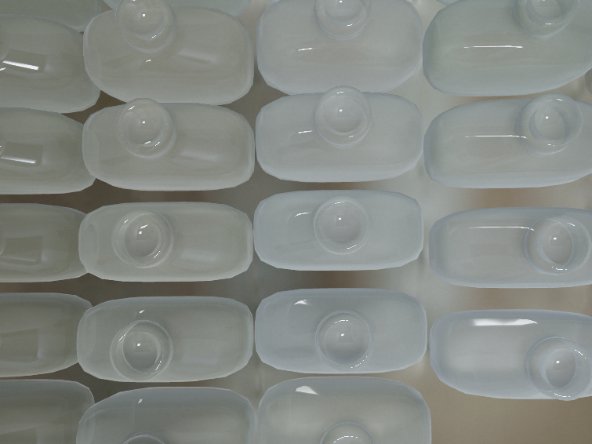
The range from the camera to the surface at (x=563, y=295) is 0.159 m.
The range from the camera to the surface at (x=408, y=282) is 0.161 m.
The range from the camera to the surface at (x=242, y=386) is 0.160 m.
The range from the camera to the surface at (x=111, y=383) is 0.161 m.
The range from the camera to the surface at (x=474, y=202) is 0.162 m.
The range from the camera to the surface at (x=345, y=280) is 0.161 m.
